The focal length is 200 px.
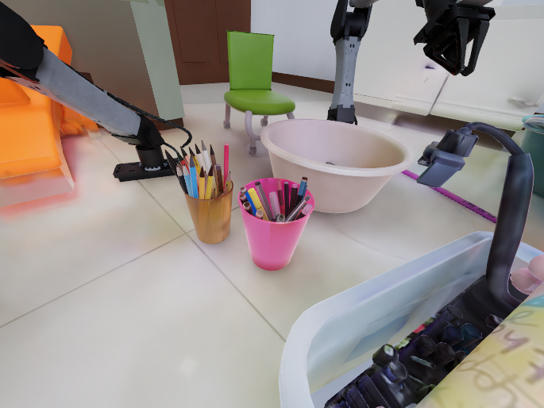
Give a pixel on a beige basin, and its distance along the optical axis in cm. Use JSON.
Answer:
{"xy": [366, 169], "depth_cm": 38.2}

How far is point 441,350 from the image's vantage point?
168 millimetres

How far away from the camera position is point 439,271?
0.655 feet

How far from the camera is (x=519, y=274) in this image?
175 millimetres

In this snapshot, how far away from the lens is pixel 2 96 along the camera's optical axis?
527mm

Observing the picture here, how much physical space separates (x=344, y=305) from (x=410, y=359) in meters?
0.10

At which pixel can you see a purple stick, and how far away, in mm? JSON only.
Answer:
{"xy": [457, 198], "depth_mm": 590}

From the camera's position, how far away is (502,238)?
7.70 inches

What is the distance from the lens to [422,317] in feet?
0.90

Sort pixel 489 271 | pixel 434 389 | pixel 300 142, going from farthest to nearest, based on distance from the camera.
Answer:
1. pixel 300 142
2. pixel 489 271
3. pixel 434 389

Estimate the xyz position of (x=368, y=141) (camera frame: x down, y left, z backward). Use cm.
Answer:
(-18.6, -28.6, -62.1)

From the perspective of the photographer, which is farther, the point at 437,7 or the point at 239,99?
the point at 239,99

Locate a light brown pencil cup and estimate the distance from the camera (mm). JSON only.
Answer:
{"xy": [203, 211], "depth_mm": 337}

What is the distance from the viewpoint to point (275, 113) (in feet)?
2.28

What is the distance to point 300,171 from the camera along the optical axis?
431 mm

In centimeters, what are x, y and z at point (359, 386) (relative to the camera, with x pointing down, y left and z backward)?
(14.1, -6.7, -15.7)

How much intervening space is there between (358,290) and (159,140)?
1.912 feet

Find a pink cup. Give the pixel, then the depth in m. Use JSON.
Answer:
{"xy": [260, 236], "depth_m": 0.293}

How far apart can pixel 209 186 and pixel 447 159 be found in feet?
0.91

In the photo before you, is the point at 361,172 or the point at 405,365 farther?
the point at 361,172

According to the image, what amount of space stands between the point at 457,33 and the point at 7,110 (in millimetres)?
1047

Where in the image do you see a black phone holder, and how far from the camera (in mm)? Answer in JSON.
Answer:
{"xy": [510, 234], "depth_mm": 192}
